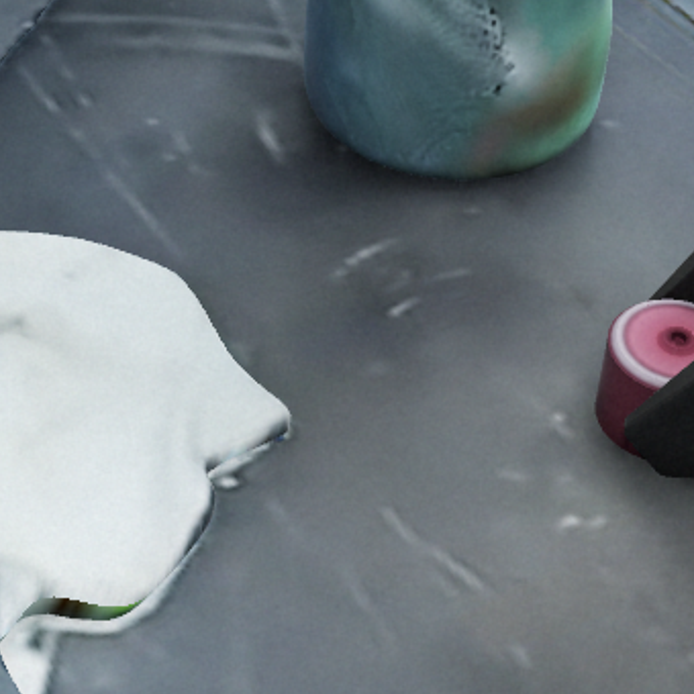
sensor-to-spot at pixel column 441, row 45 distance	39.0 cm.
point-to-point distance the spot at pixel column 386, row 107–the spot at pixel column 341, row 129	1.7 cm.
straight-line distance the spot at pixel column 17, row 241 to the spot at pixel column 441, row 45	9.8 cm.
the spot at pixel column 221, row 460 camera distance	35.2 cm.
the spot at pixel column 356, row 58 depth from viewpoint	40.1 cm.
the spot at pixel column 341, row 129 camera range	41.6 cm.
